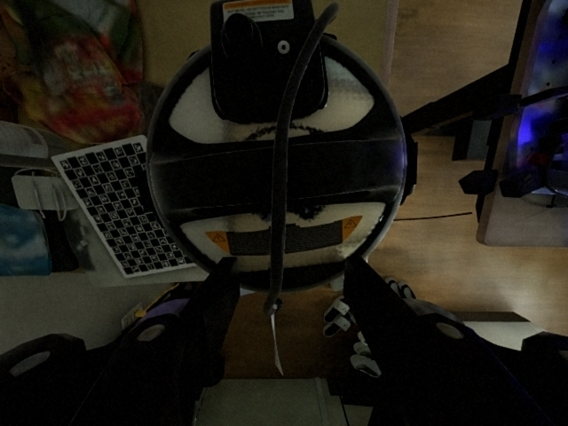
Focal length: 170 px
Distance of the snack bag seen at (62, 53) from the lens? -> 31.0 cm.
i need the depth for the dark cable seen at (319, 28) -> 11.2 cm.
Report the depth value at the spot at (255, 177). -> 9.9 cm.
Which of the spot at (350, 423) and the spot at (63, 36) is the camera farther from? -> The spot at (350, 423).
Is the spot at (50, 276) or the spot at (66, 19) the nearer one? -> The spot at (66, 19).
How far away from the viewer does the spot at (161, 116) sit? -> 14.2 cm.
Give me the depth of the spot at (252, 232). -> 15.8 cm.
